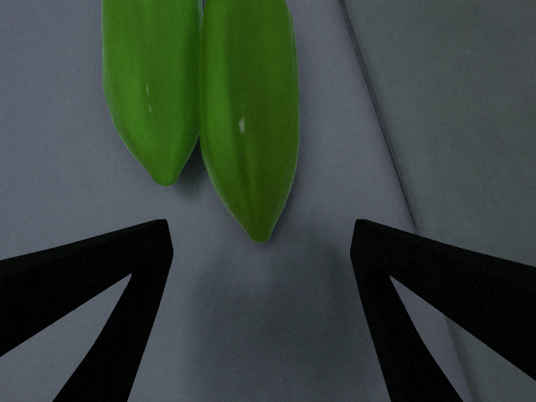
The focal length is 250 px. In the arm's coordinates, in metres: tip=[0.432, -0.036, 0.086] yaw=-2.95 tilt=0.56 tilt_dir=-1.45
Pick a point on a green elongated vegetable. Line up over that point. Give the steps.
Green elongated vegetable: at (251, 55)
Spot straight below the gripper: (260, 232)
Gap right in the picture ≈ -0.005 m
Gap up in the picture ≈ 0.076 m
Picture right, in the arm's axes = (cos(yaw), sin(yaw)) = (cos(-2.95), sin(-2.95)) = (-0.982, -0.190)
Picture up, in the arm's axes = (-sin(yaw), cos(yaw)) = (0.190, -0.982)
Move = gap right * picture right + gap up * picture up = -0.005 * (-0.982, -0.190) + 0.076 * (0.190, -0.982) = (0.019, -0.074) m
Target = tip + move = (0.432, -0.036) + (0.019, -0.074) = (0.451, -0.110) m
Length of the move = sqrt(0.019^2 + (-0.074)^2) = 0.076 m
Lined up to begin with (within 0.02 m)? 0.076 >= 0.02, so no
